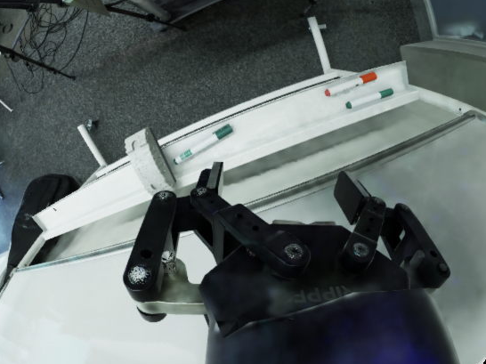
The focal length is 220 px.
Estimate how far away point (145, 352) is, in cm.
15.1
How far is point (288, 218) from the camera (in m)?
0.231
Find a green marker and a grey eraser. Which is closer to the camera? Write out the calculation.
Green marker: at (177, 159), depth: about 46.2 cm
Grey eraser: at (149, 146), depth: about 40.3 cm
Depths: 40.3 < 46.2
Closer: grey eraser
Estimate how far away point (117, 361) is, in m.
0.146
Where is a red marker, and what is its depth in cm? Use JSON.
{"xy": [330, 92], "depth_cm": 38.6}
